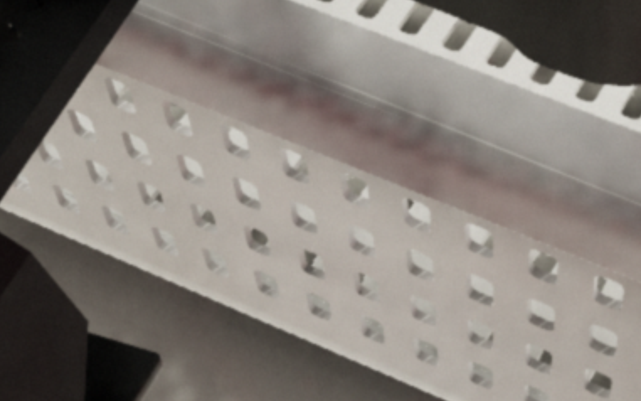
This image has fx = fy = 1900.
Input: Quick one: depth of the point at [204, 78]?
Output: 8.9 inches
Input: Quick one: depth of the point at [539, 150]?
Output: 8.4 inches
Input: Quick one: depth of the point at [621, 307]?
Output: 10.0 inches
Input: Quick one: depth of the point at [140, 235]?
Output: 12.4 inches
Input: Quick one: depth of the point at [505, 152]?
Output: 8.4 inches
